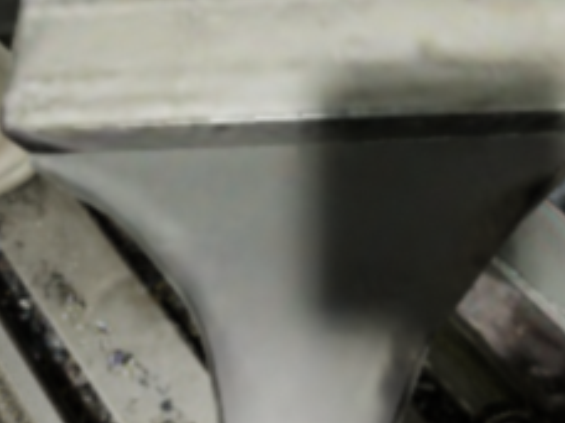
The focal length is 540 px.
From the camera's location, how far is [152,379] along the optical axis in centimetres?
25.4

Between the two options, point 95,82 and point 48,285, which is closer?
point 95,82

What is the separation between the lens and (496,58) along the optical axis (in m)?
0.093

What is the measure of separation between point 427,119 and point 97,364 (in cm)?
21.9

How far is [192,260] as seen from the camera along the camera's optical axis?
89 mm

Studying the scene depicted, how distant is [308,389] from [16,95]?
7.2 centimetres

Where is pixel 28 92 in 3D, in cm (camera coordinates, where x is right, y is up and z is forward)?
(-4.4, 2.1, 9.9)

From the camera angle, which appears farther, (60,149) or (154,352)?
(154,352)

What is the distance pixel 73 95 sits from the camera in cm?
9.8

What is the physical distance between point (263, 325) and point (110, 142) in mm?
45

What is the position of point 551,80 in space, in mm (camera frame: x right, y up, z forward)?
(48, 23, 90)

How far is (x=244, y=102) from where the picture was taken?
9.5 cm

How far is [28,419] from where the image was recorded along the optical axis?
25.5 cm

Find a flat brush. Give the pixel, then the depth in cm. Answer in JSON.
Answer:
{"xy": [422, 45], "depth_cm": 9.5}

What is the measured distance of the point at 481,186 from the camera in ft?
0.287

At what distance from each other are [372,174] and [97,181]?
0.047 metres

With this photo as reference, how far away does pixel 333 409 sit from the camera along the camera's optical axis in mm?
80

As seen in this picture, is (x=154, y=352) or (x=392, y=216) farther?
(x=154, y=352)

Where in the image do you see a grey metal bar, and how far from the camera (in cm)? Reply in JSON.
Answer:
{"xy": [563, 325], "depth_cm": 13.4}
